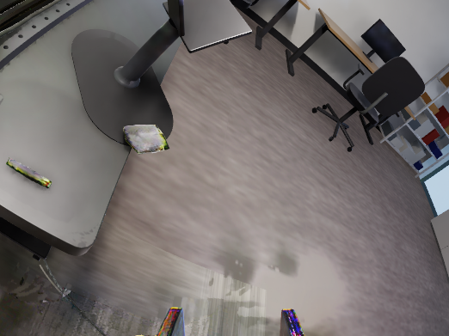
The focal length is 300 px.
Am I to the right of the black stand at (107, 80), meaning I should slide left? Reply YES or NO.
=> YES
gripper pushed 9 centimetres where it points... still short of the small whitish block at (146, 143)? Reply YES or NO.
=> YES
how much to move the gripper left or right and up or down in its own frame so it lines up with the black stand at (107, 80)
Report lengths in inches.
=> The sideways and vertical offset from the gripper's axis to the black stand at (107, 80) is 5.5 inches to the left and 6.9 inches up.
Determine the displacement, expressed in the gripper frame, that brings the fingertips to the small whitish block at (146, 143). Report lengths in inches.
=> You'd move 3.4 inches to the left, 4.0 inches up and 5.6 inches forward.
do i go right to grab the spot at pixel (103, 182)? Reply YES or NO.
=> NO
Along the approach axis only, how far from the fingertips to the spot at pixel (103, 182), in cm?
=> About 10.1 centimetres along the axis.
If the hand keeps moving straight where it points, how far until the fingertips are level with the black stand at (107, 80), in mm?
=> Looks like 158 millimetres.
